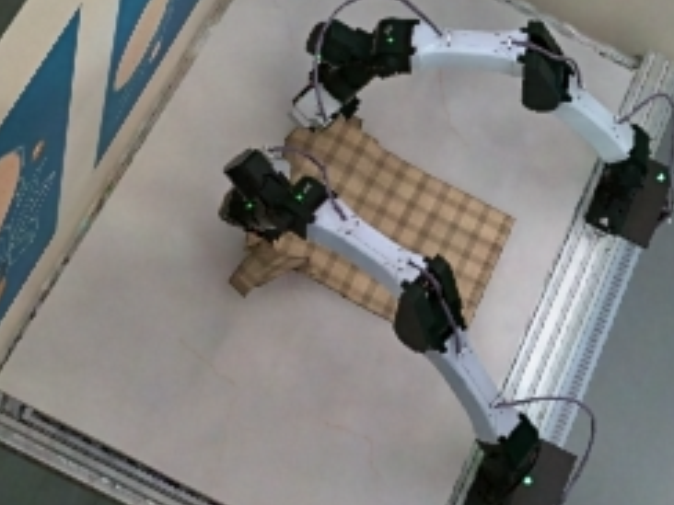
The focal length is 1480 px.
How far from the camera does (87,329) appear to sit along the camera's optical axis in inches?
91.80

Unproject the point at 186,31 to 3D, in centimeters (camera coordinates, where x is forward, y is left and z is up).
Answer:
(251.5, 25.4, 37.2)

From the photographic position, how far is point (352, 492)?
2314 millimetres

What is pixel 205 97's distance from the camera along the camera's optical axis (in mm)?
2557

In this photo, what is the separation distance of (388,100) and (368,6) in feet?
0.644

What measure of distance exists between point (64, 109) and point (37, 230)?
0.269 meters

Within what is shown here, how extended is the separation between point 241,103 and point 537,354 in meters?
0.667

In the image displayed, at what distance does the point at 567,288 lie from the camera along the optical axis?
2.561 m

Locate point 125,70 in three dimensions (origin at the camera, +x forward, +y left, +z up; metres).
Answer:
(2.161, 0.307, 0.264)

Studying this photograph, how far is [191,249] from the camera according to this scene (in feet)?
7.974

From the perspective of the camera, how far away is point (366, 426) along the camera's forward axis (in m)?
2.366

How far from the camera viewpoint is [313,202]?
2.164m

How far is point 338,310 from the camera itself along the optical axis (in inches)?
96.16

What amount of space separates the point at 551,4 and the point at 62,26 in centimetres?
138.6

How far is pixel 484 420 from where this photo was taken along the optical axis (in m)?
2.227

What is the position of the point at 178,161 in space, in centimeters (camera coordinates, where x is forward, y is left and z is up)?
(249.3, 26.7, 15.3)
